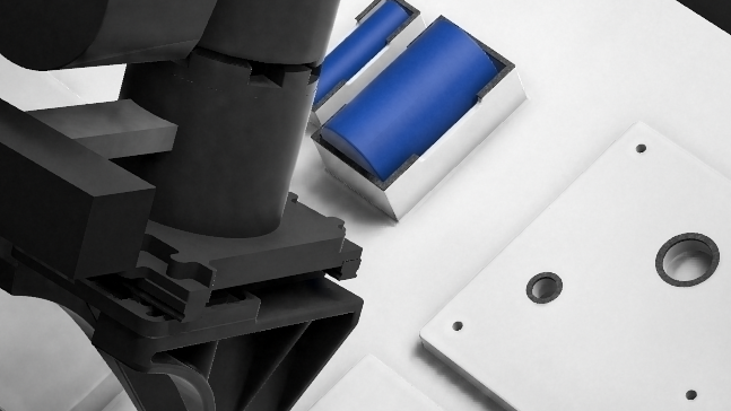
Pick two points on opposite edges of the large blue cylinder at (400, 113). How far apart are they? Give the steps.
Actual span ≈ 6.0 cm
Opposite edges: (352, 159), (476, 43)
Apparent span = √((476 − 352)² + (159 − 43)²) = 170 px
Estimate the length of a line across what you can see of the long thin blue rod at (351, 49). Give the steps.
Actual span ≈ 1.2 cm
Opposite edges: (343, 40), (366, 65)
Apparent span = √((366 − 343)² + (65 − 40)²) = 34 px
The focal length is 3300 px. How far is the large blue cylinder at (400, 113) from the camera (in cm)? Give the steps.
Distance from the camera = focal length × actual span ÷ apparent span = 3300 × 6.0 ÷ 170 = 116.5 cm
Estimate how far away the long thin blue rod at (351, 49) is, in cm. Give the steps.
Distance from the camera = focal length × actual span ÷ apparent span = 3300 × 1.2 ÷ 34 = 116.5 cm
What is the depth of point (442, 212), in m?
1.151
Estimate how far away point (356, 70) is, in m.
1.185
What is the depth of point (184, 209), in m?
0.973
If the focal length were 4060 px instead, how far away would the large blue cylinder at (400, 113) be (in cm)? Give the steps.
Distance from the camera = focal length × actual span ÷ apparent span = 4060 × 6.0 ÷ 170 = 143.3 cm
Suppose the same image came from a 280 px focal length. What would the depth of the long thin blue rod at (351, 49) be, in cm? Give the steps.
Distance from the camera = focal length × actual span ÷ apparent span = 280 × 1.2 ÷ 34 = 9.9 cm
